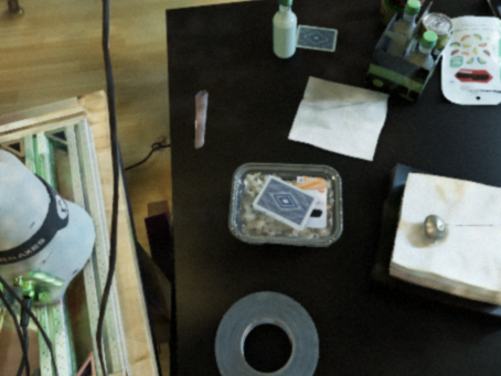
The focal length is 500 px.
estimated width of the white paper napkin located at (334, 111): 17 cm
